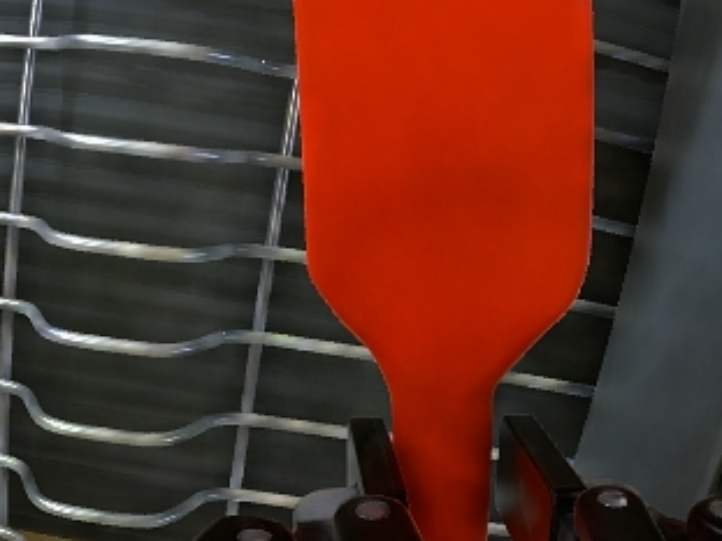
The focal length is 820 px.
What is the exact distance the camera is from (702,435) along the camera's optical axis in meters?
0.203

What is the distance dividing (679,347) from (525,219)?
0.103 m

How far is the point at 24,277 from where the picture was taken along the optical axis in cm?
29.0

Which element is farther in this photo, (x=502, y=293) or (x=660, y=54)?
(x=660, y=54)

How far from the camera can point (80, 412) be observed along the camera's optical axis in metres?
0.302

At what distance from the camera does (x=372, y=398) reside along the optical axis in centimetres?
30.8

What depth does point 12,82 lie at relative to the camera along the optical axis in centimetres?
27.7

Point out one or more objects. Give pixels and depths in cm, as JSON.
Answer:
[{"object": "red spatula", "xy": [432, 138], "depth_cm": 14.7}]

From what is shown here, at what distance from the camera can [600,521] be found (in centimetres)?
11.7

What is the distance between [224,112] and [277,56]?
27 millimetres

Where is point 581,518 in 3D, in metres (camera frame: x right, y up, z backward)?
(0.035, -0.038, -0.122)

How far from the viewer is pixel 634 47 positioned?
287mm

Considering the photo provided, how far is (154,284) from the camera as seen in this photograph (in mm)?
295

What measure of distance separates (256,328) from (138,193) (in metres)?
0.065

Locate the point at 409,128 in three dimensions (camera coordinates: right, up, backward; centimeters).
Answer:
(0.9, 2.6, -14.7)

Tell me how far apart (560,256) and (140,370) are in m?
0.192
